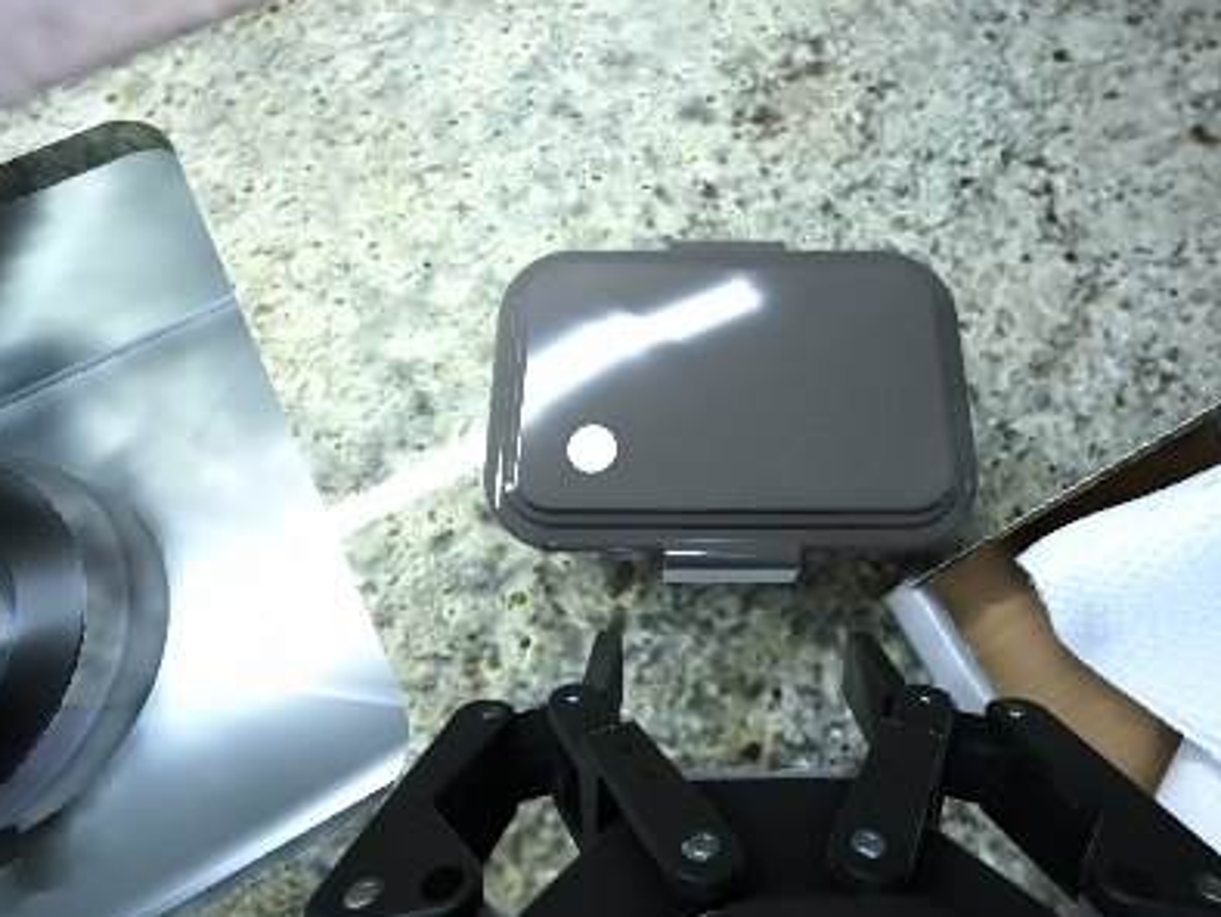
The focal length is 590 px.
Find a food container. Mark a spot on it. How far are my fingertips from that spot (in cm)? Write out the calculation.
Where the fingertips would meet: pixel (732, 651), depth ≈ 19.3 cm
Food container: pixel (602, 438), depth ≈ 21.0 cm
Forward = object depth − fingertip depth = 21.0 − 19.3 = 1.7 cm
Right of the fingertips ≈ -4.4 cm
Down from the fingertips ≈ -7.0 cm
Distance = √(forward² + right² + down²) = √(1.7² + (-4.4)² + (-7.0)²) = 8.4 cm
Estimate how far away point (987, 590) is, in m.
0.268
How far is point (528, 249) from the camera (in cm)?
31.8
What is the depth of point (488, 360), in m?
0.301
